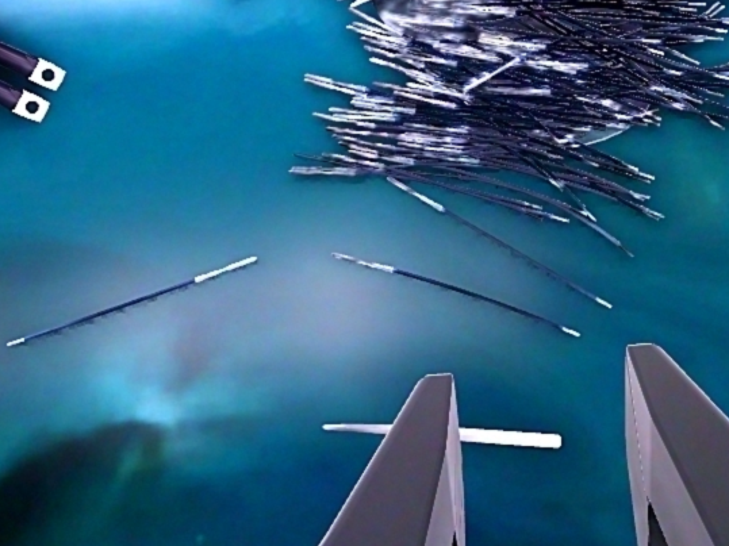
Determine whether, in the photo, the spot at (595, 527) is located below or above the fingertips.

below

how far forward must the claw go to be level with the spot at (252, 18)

~311 millimetres

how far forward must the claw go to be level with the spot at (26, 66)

~294 millimetres

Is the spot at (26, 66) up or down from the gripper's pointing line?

down

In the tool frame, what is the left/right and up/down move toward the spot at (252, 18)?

left 90 millimetres, down 95 millimetres

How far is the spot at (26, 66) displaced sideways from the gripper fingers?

left 172 millimetres

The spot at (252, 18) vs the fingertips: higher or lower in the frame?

higher

